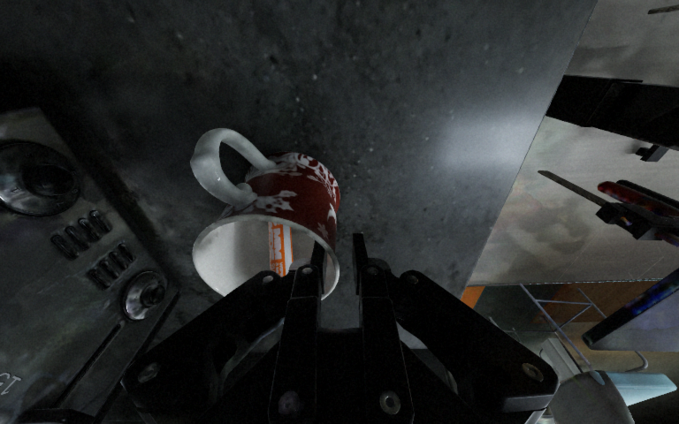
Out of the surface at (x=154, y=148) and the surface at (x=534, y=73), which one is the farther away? surface at (x=154, y=148)
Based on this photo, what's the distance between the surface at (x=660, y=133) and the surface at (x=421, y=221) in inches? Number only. 15.3
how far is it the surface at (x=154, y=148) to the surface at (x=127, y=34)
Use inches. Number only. 3.1
